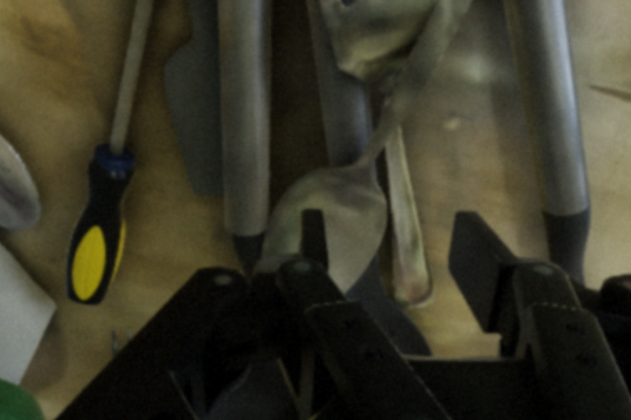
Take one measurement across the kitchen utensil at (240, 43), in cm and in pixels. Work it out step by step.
Actual span: about 1.9 cm
Edge pixels: (219, 43), (270, 43)
Span in pixels = 270 - 219 = 51 px
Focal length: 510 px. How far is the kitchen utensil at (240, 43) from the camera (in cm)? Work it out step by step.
Distance = focal length * actual span / span in pixels = 510 * 1.9 / 51 = 19.0 cm
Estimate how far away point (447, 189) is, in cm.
25.5
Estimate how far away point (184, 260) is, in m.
0.293
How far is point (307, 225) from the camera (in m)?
0.152
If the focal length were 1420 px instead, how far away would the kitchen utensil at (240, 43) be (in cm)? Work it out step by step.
Distance = focal length * actual span / span in pixels = 1420 * 1.9 / 51 = 52.9 cm
